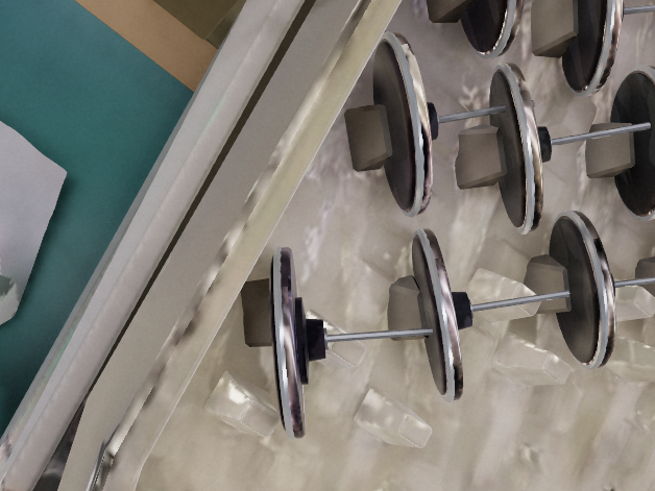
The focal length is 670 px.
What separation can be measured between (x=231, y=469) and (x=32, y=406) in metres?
0.134

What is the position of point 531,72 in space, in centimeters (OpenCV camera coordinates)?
(5.3, -4.5, 18.1)

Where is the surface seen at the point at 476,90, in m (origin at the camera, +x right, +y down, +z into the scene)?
(0.037, -0.039, 0.174)

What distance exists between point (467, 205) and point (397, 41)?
54 millimetres

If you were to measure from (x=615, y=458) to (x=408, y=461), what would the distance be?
0.067 m

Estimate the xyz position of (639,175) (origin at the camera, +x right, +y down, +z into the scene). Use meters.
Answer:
(0.079, -0.018, 0.176)

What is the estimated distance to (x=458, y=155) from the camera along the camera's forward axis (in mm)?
169

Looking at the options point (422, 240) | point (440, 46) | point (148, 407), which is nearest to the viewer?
point (148, 407)

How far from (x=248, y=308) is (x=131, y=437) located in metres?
0.043

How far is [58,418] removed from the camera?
6.48 inches

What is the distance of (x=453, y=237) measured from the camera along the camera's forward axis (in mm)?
171

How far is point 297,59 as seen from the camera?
148 mm

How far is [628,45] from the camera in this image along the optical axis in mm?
195

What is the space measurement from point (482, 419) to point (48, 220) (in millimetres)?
200

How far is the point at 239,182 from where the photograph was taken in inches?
5.20

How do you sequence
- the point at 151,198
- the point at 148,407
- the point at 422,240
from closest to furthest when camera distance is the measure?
the point at 148,407 < the point at 422,240 < the point at 151,198

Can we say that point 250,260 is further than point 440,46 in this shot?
No

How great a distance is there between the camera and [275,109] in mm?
140

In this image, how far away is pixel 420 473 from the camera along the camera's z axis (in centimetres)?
16.7

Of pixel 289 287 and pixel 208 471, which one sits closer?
pixel 289 287

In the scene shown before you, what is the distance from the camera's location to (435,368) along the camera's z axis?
15.0 cm

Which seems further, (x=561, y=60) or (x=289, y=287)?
(x=561, y=60)

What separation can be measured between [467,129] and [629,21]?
6.7 cm
